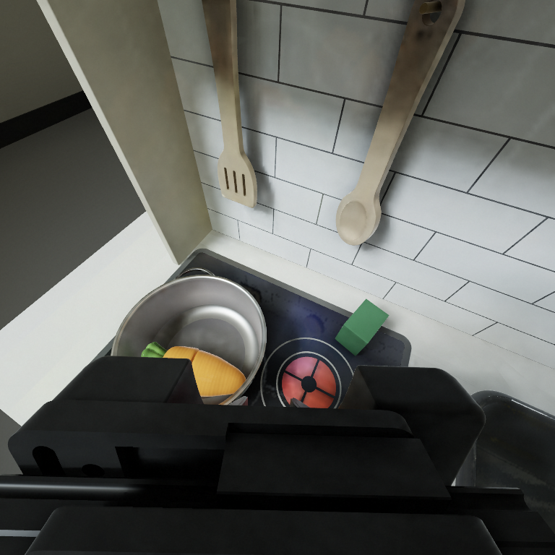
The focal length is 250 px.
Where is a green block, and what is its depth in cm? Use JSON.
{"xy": [369, 324], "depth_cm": 22.7}
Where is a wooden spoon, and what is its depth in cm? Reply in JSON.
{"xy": [416, 41], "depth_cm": 11.3}
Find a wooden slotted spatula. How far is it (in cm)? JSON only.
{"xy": [240, 178], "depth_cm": 22.3}
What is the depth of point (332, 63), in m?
0.15
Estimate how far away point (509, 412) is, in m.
0.23
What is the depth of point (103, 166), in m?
1.35
